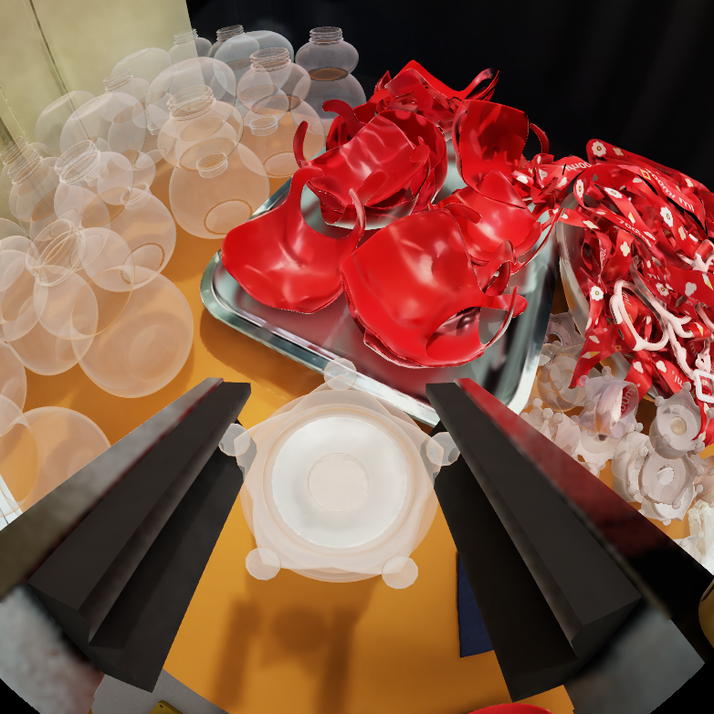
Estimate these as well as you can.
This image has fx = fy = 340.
TCP approach distance the red lanyard strap at 697,288:
2.9 inches
fingertips → the bottle at 127,356:
6.7 inches
the red lanyard strap at 697,288 sideways correction:
right 10.1 inches
the red curved plastic shell at 480,140 L/R of the jaws:
right
fingertip offset to the translucent bottle at 217,199:
left 4.1 inches, up 3.9 inches and forward 7.6 inches
fingers to the red curved plastic shell at 480,140 forward along the approach axis:
8.8 inches
